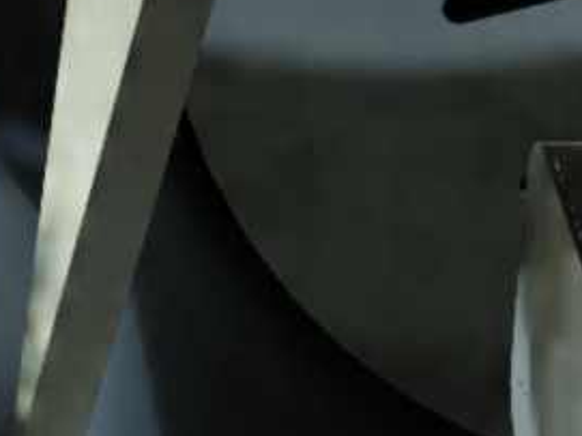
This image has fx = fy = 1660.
Q1. If you measured straight from the point at x=147, y=260 to the point at x=507, y=284 with a ruler, what would you get (centimetres)? A rough figure will do. Just the number.
A1. 5

Q2. Compare the point at x=157, y=179 with the point at x=31, y=56: which one is closer to the camera?
A2. point at x=157, y=179

Q3. How far does the camera sit from the point at x=507, y=284 (centimetres)? A rough figure will do. Just the number.
A3. 21

